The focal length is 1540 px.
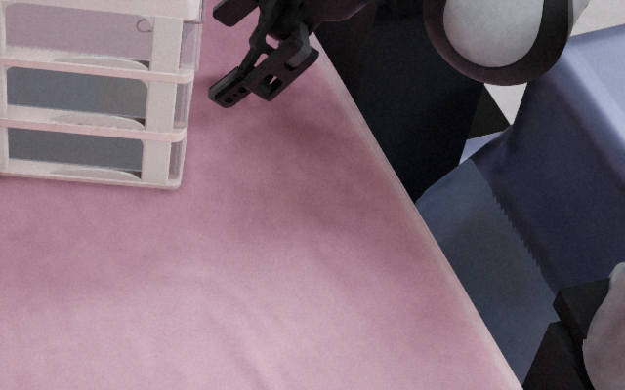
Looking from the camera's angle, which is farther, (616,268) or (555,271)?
(555,271)

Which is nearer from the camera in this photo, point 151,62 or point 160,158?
point 151,62

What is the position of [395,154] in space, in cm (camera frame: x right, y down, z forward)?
(8.5, -4.1, 157.6)

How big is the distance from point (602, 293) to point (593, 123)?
197 millimetres

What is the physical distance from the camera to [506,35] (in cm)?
100.2

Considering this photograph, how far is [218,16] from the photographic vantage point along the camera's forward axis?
126.6cm

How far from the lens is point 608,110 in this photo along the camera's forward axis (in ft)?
4.336

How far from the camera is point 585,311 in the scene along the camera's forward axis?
1170 mm

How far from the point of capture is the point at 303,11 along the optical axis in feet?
3.790

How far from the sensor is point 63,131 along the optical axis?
116.2 centimetres

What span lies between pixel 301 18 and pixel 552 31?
0.742ft

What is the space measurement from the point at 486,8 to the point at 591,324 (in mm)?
288

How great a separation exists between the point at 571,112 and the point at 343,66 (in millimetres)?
257

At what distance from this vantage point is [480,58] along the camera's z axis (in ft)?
3.336

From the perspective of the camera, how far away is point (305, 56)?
3.760 ft

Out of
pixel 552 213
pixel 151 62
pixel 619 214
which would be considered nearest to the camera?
pixel 151 62

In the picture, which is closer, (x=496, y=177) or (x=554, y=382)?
(x=554, y=382)

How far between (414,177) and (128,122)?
526 mm

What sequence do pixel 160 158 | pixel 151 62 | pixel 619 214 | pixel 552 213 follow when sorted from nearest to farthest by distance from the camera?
pixel 151 62 → pixel 160 158 → pixel 619 214 → pixel 552 213

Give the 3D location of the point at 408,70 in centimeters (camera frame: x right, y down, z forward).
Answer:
(9.2, -11.9, 147.7)

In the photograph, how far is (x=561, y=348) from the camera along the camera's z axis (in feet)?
3.852

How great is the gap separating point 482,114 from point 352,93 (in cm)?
50.5

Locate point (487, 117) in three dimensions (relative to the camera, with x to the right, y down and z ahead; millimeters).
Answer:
(223, -99, 1961)
